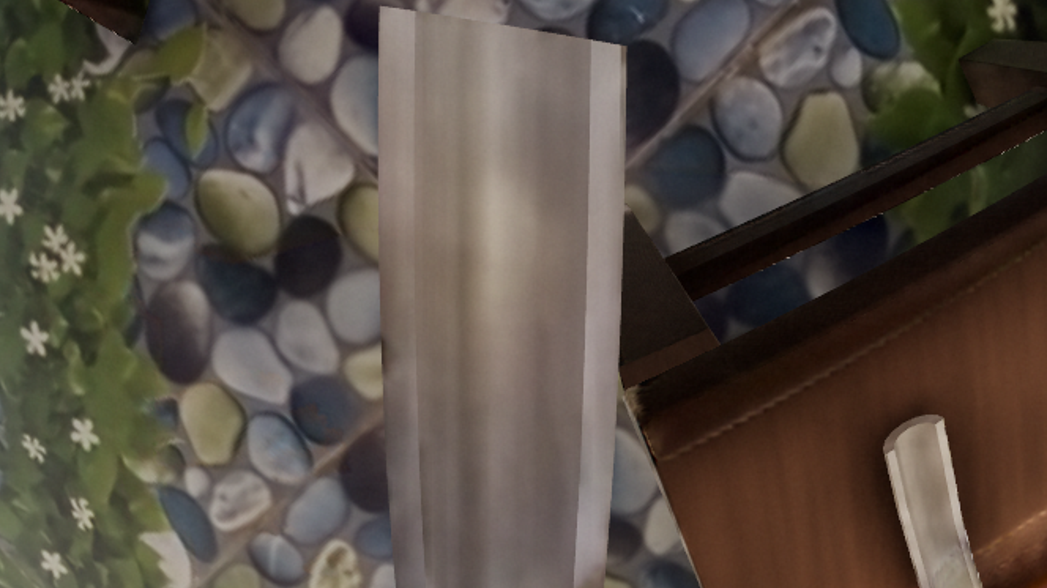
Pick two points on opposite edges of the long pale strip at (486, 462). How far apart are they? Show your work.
True span ≈ 2.3 cm
Edges: (386, 462), (612, 462)
Span in pixels = 612 - 386 = 226 px
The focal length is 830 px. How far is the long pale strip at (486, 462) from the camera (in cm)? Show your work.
Depth = focal length × true span / span in pixels = 830 × 2.3 / 226 = 8.4 cm
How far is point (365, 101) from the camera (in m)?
0.430
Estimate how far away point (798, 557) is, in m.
0.186
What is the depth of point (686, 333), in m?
0.226
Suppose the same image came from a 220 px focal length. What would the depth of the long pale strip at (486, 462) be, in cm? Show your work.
Depth = focal length × true span / span in pixels = 220 × 2.3 / 226 = 2.2 cm
